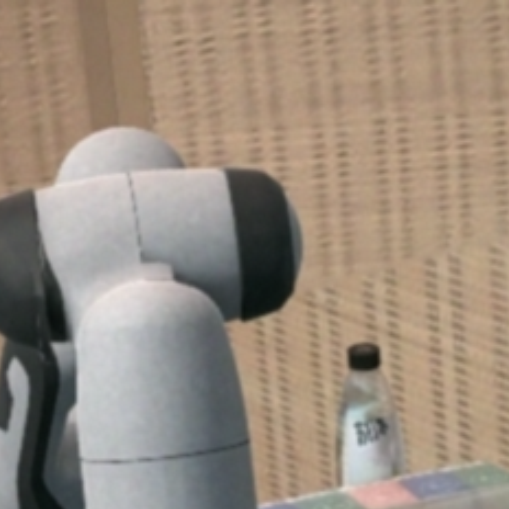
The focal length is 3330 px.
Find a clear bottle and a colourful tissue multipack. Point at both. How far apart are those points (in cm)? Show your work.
Clear bottle: pixel (363, 413), depth ≈ 302.5 cm
Colourful tissue multipack: pixel (426, 505), depth ≈ 296.7 cm
Gap across the image ≈ 10.0 cm
Depth gap = 302.5 - 296.7 = 5.8 cm
Straight-line distance = √(gap across the image² + depth gap²) = √(10.0² + 5.8²) = 11.6 cm
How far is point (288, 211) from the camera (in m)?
2.201
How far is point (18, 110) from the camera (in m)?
3.593
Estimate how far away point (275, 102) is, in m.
3.606
